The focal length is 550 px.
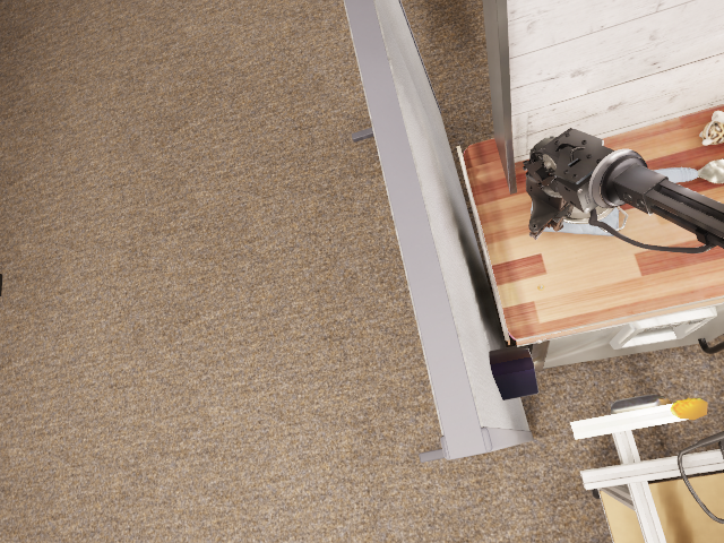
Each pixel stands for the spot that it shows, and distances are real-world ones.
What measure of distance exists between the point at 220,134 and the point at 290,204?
1.110 feet

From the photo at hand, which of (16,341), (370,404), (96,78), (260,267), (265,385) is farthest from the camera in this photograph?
(96,78)

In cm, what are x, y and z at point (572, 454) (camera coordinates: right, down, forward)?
(42.5, 36.8, 109.9)

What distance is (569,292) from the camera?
0.685 meters

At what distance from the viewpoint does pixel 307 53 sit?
158.0cm

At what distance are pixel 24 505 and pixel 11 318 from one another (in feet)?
1.719

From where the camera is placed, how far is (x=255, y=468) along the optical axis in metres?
1.267

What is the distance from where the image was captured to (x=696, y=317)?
2.389 ft

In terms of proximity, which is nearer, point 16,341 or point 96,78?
point 16,341

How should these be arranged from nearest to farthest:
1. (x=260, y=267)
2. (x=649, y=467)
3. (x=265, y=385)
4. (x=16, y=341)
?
(x=649, y=467), (x=265, y=385), (x=260, y=267), (x=16, y=341)

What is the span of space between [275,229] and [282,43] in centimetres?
59.1

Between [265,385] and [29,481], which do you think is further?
[29,481]

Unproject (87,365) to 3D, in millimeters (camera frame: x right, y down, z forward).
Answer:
(-741, 255, 1474)

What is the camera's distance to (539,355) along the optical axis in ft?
3.121

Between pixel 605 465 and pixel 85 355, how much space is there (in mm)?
1309

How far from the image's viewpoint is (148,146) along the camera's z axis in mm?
1642

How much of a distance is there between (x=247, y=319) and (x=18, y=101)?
1.220 m

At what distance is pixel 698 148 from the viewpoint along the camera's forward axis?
693mm

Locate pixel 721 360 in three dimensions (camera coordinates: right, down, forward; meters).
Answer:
(0.708, 0.175, 1.076)

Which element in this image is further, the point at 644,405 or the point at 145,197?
the point at 145,197

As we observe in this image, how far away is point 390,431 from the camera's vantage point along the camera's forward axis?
120.9 centimetres

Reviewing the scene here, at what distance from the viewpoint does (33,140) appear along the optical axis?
1.784 metres

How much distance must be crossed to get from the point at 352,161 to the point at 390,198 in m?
0.945
